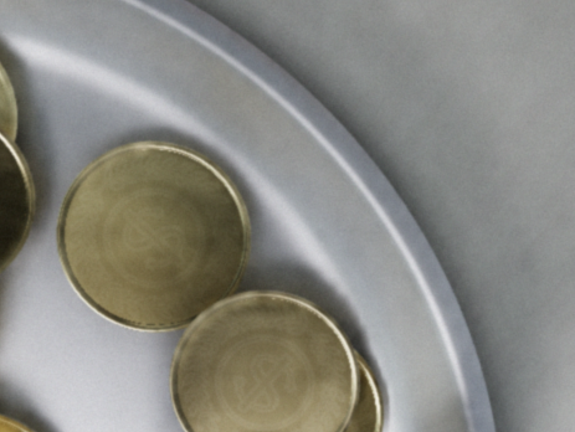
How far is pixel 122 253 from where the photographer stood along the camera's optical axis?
0.14 meters

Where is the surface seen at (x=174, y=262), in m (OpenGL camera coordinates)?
(-0.020, -0.008, -0.141)

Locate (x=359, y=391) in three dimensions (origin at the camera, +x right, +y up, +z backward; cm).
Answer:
(1.3, -3.1, -14.1)

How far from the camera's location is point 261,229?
143 mm

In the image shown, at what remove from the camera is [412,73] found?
0.465 feet

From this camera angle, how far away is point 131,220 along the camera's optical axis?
14.0cm

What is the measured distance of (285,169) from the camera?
5.36 inches

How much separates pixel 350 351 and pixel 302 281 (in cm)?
1.5

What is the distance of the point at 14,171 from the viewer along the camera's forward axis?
13.7 cm

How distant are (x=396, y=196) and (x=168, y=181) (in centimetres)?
4.0

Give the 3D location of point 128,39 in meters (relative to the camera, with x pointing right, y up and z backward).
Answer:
(-0.025, 0.028, -0.130)

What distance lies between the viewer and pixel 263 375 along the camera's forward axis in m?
0.14

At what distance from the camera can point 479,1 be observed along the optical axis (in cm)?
14.0

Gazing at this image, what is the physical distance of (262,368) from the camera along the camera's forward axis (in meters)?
0.14
